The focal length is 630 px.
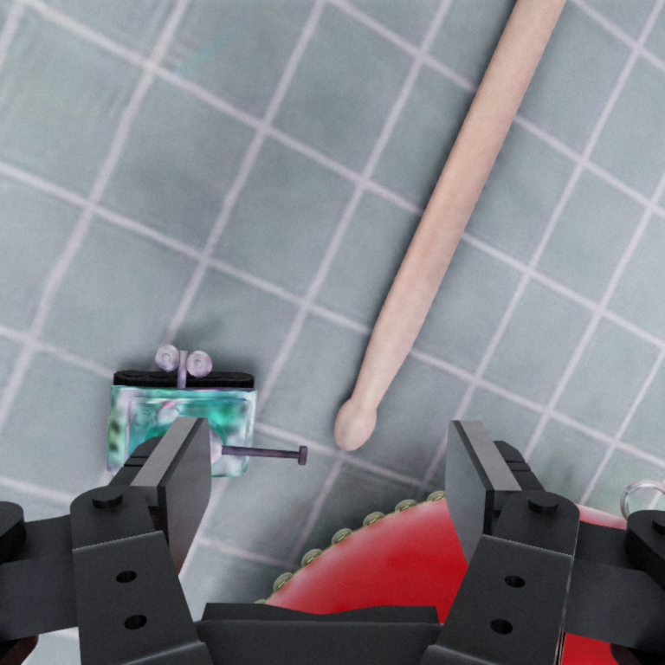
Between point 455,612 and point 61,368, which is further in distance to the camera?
point 61,368

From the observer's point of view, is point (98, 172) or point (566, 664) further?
point (98, 172)

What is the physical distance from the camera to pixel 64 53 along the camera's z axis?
18.5 cm

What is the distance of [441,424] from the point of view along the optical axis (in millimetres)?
247

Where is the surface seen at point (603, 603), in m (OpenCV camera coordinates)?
(0.044, 0.044, 0.102)

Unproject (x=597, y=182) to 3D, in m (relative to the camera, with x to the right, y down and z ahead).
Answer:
(0.102, -0.058, 0.244)

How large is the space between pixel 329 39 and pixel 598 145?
0.111m

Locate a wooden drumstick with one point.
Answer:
[368, 390]

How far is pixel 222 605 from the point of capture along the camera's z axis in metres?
0.085

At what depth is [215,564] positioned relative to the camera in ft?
0.758

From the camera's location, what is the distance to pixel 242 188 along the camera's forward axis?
0.680 feet

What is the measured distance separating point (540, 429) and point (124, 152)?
0.189m

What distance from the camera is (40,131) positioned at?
188 mm

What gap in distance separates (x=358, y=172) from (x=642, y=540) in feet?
0.501

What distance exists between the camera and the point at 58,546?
0.339 feet

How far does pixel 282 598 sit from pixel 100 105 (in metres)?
0.167

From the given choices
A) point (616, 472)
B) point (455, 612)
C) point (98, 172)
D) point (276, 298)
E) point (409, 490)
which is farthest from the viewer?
point (616, 472)

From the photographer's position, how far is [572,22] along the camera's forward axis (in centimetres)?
22.8
